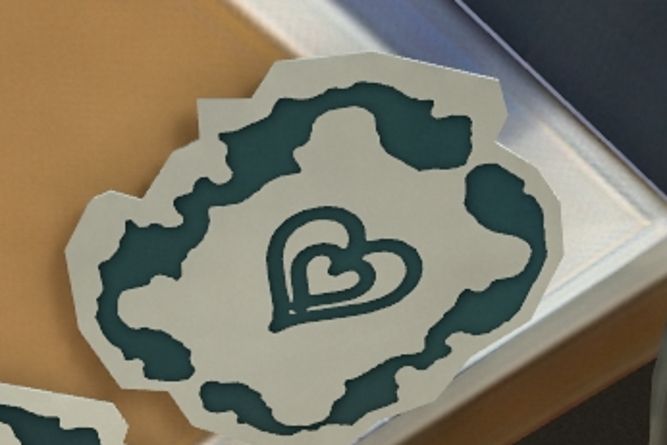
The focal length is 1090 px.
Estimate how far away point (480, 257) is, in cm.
13.2
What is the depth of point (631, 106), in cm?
12.5
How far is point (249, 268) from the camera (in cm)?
13.3
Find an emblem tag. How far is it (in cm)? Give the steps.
Pixel: (376, 243)
Edge pixels: (102, 363), (506, 148)
Apparent size = sqrt((506 - 102)^2 + (363 - 148)^2) = 458 px
Actual size ≈ 5.9 cm
Depth = focal length * actual size / apparent size = 1090 * 5.9 / 458 = 14.0 cm
